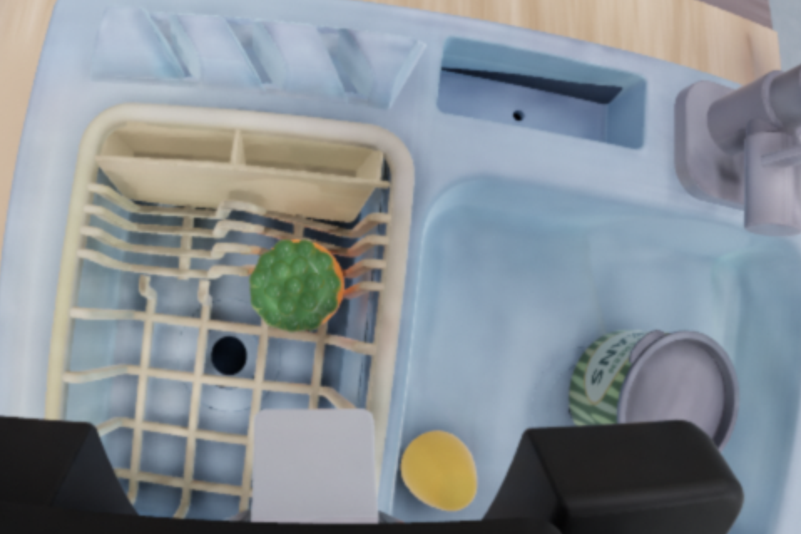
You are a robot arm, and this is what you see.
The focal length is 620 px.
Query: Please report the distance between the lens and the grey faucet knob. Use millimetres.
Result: About 175 mm
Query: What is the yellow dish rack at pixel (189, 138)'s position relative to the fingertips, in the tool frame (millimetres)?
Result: Left by 50 mm / up by 68 mm / forward by 131 mm
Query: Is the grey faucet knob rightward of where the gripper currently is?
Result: Yes
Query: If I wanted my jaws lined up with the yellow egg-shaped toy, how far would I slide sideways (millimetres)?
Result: Right by 55 mm
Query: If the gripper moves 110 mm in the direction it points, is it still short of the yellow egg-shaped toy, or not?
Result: No
